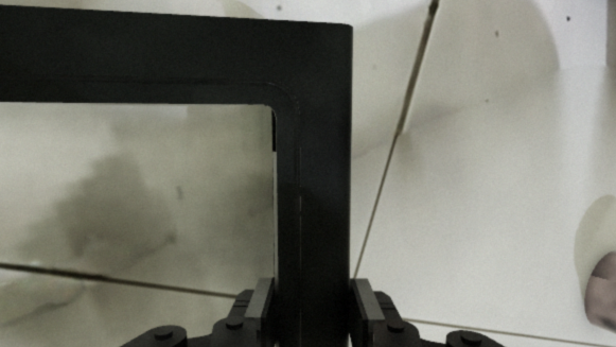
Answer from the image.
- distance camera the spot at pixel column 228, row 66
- ~123 millimetres
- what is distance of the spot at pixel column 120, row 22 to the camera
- ~114 millimetres
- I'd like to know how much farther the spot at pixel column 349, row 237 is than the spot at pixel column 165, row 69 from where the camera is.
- ~22 millimetres
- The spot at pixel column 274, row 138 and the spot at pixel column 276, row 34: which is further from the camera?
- the spot at pixel column 274, row 138
